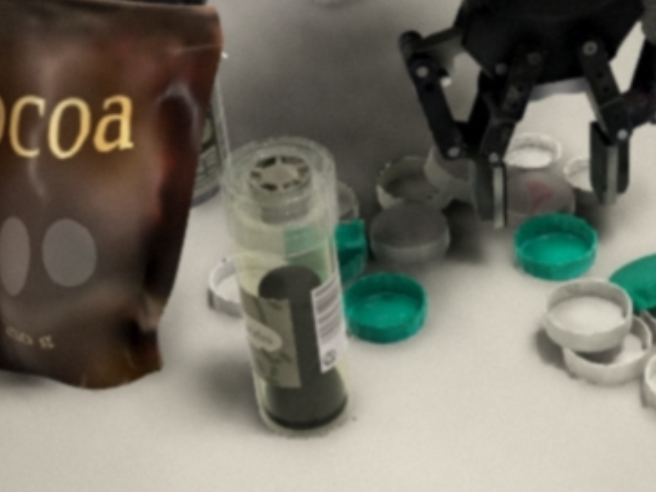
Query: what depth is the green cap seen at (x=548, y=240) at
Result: 799 millimetres
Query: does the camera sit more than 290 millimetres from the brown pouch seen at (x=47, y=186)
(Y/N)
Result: Y
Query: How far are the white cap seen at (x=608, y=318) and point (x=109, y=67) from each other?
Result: 252 millimetres
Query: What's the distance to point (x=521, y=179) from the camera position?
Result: 824 millimetres
